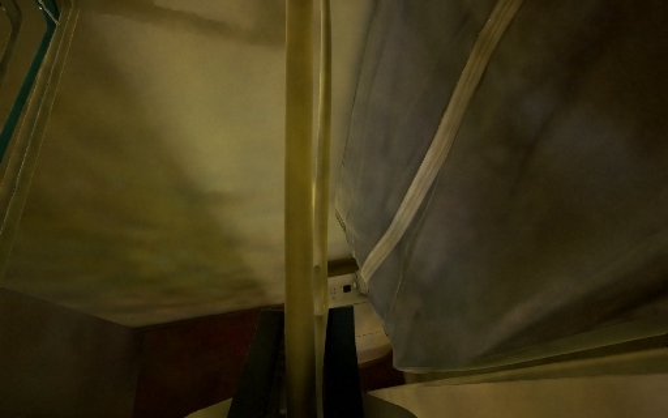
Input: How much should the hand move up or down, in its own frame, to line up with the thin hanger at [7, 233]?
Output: down 1.0 inches
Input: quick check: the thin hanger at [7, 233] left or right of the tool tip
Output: left
